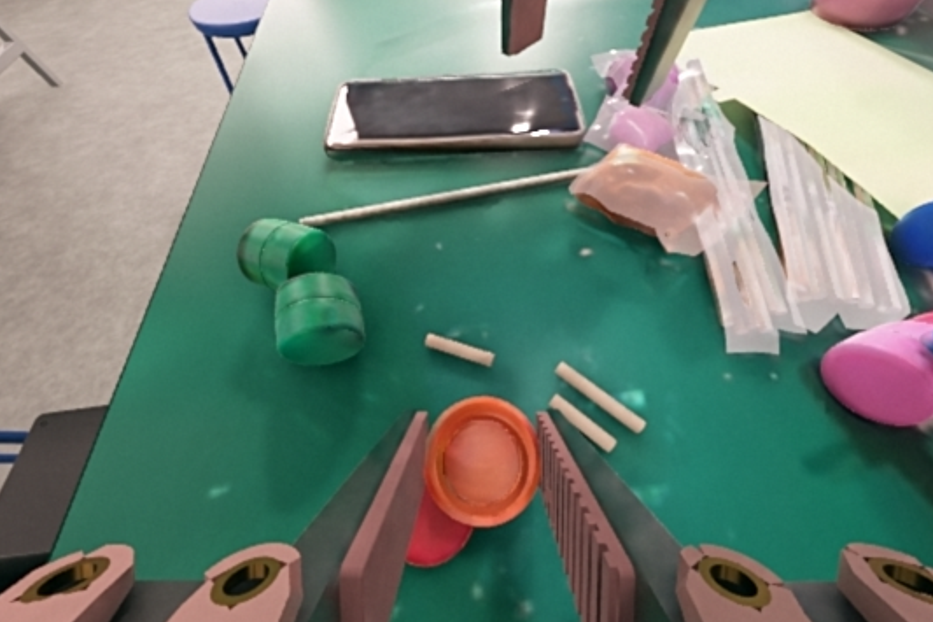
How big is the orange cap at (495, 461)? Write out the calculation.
Real size ~ 3.2 cm
Endpoints: (425, 461), (540, 461)
Size in the image = 540 - 425 = 115 px
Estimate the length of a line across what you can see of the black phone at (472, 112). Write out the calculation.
Real size ~ 16.6 cm
Endpoints: (327, 120), (582, 107)
Size in the image = sqrt((582 - 327)**2 + (120 - 107)**2) = 255 px
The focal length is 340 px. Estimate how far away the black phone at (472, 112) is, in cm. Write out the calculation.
Distance from the camera = focal length * real size / size in the image = 340 * 16.6 / 255 = 22.1 cm
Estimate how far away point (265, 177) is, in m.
0.208
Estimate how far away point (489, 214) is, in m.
0.190
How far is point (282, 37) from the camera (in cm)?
29.8
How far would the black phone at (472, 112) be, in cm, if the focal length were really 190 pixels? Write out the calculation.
Distance from the camera = focal length * real size / size in the image = 190 * 16.6 / 255 = 12.4 cm
